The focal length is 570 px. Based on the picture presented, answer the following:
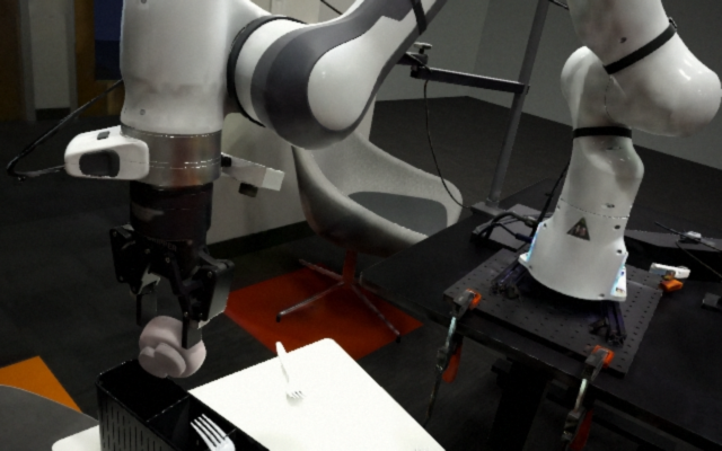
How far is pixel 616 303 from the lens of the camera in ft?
3.20

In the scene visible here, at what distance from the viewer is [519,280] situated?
1063mm

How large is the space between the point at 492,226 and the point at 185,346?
69.9cm

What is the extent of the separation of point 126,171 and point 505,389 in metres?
0.75

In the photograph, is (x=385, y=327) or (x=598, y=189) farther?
(x=385, y=327)

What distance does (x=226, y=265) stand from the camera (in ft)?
1.77

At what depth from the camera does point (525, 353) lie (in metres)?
0.86

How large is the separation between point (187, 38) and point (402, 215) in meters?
1.83

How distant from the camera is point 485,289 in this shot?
100.8 centimetres

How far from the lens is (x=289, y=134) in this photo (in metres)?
0.47

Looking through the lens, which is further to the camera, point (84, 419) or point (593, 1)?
point (84, 419)

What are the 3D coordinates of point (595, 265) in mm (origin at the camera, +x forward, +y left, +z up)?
(919, -378, -65)

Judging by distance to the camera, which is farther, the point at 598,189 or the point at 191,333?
the point at 598,189

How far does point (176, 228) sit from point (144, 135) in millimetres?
88

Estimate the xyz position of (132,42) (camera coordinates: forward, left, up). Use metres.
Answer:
(0.453, 0.182, 0.146)

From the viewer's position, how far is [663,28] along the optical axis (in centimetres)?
76.3

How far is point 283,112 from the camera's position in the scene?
0.45m
